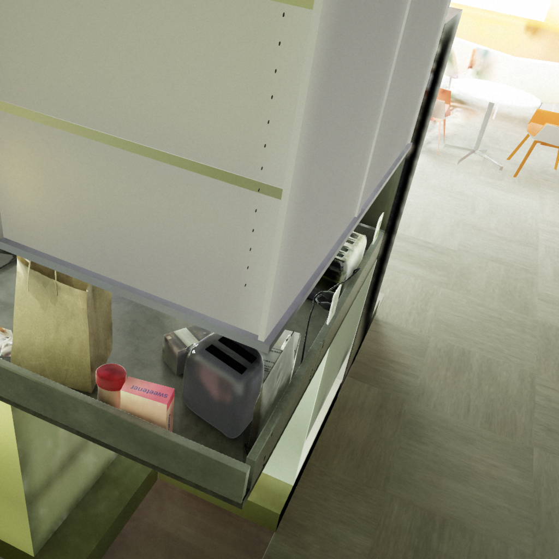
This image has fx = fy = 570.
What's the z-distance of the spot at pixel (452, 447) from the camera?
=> About 272 centimeters.
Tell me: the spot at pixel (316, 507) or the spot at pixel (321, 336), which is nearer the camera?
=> The spot at pixel (321, 336).
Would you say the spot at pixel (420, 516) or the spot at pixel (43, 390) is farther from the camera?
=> The spot at pixel (420, 516).
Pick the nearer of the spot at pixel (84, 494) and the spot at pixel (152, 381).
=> The spot at pixel (152, 381).
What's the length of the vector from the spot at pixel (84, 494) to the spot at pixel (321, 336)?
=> About 111 centimeters.
